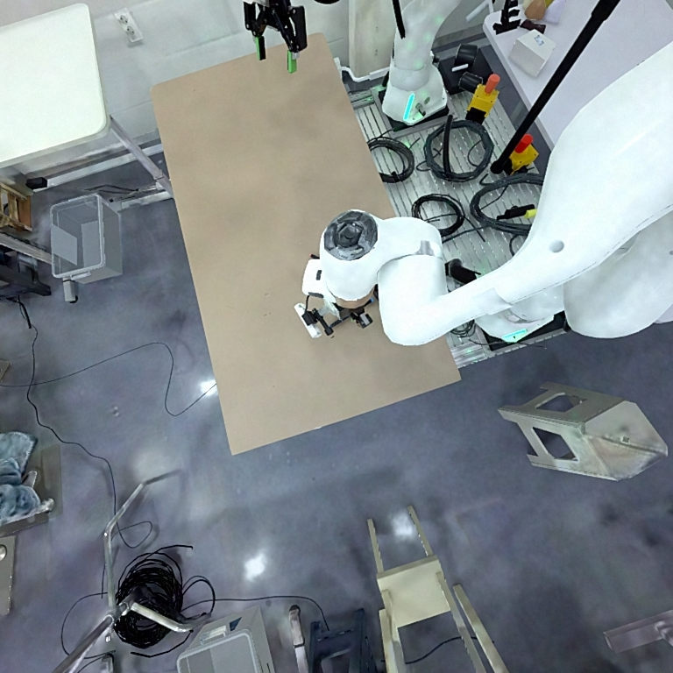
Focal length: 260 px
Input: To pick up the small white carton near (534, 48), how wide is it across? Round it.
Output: The small white carton near (534, 48): about 12 centimetres.
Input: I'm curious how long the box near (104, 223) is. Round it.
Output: I'd put the box near (104, 223) at 54 centimetres.
